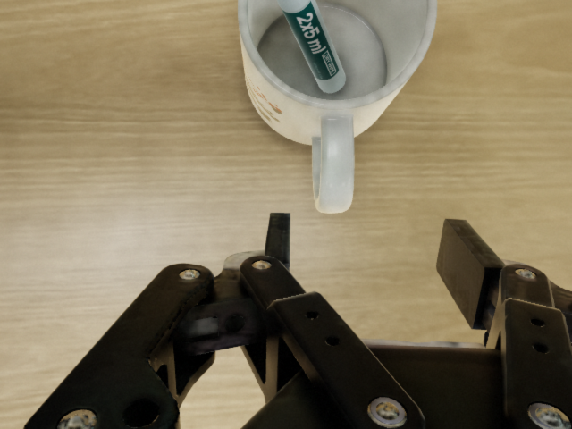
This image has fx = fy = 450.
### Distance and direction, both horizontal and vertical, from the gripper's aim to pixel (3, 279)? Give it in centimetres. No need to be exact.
left by 22 centimeters, then down by 9 centimeters

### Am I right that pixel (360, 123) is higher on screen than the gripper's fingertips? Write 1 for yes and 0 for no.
1

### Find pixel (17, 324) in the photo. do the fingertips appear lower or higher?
higher

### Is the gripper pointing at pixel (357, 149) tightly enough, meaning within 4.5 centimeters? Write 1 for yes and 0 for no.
1

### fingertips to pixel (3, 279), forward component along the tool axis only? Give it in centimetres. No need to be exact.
11 centimeters

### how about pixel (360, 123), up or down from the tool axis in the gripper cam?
up

